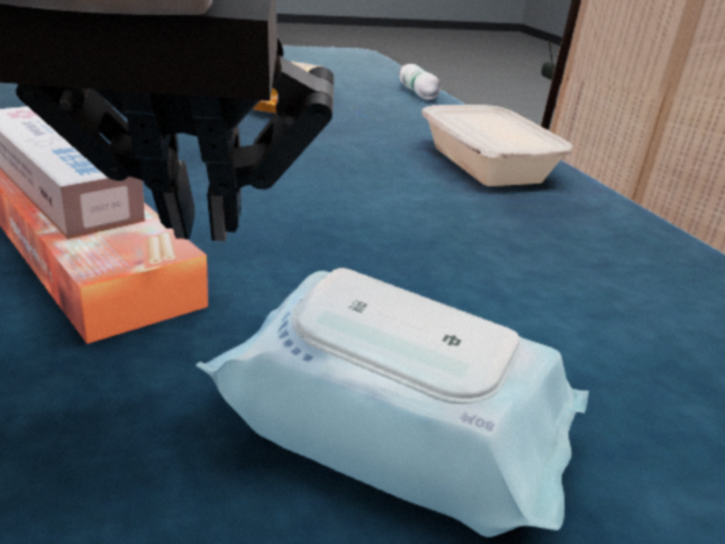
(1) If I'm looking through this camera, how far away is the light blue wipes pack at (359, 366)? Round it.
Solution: 0.33 m.
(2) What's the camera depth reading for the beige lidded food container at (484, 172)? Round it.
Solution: 0.74 m.
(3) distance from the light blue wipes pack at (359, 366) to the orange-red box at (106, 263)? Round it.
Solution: 0.21 m.
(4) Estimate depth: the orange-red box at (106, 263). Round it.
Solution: 0.44 m.
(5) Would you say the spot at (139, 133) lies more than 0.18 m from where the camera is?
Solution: Yep.
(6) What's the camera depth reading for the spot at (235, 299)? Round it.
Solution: 0.49 m.
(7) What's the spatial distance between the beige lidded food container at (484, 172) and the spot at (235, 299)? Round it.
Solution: 0.37 m.
